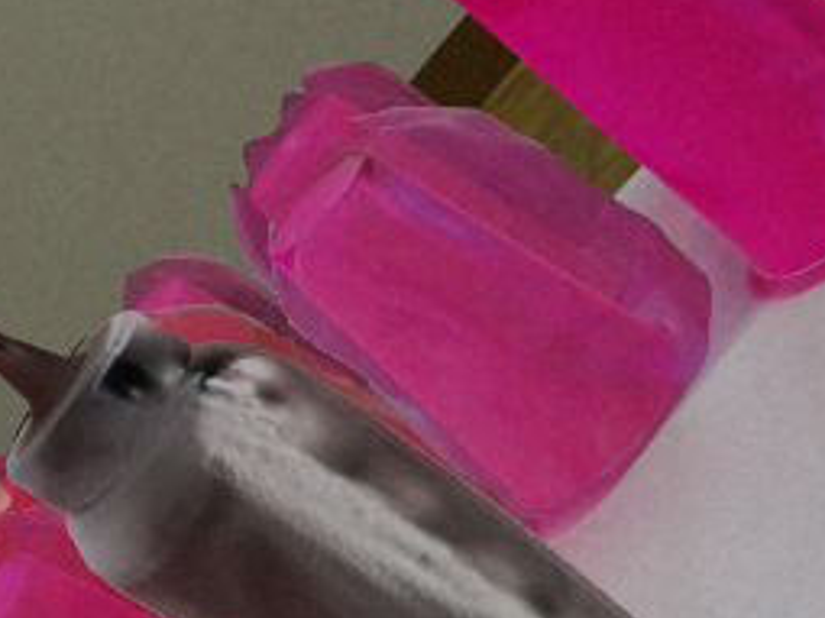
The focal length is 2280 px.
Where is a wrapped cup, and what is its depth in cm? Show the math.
Position in the image: (402, 257)
Opposite edges: (323, 150), (653, 429)
Size in the image = sqrt((653 - 323)**2 + (429 - 150)**2) = 432 px
True size ~ 13.6 cm
Distance = focal length * true size / size in the image = 2280 * 13.6 / 432 = 71.8 cm
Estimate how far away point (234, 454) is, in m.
0.429
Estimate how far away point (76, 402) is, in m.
0.429
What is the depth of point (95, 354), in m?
0.437
